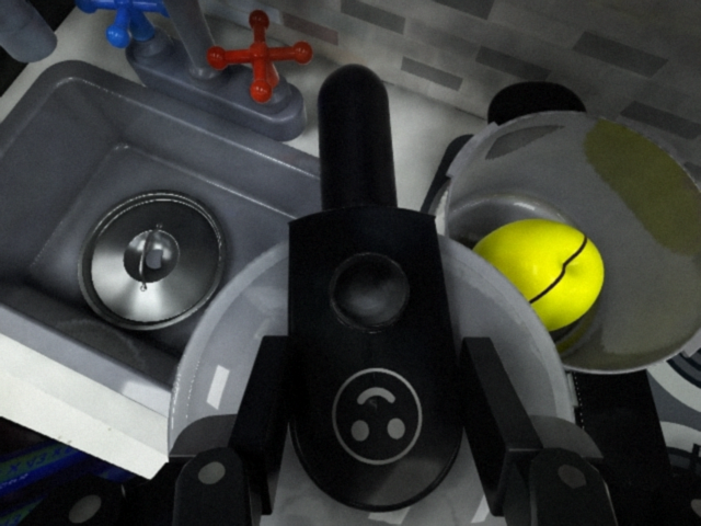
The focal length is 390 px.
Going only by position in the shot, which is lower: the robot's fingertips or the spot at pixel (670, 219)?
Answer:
The robot's fingertips.
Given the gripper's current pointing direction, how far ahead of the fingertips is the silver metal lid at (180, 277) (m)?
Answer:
0.189 m.
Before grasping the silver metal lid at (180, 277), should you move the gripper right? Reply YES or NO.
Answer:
NO.
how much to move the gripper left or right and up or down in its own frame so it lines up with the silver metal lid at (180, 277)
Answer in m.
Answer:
Left: 0.144 m; down: 0.069 m.
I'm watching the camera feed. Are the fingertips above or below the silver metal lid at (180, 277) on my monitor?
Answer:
Below.
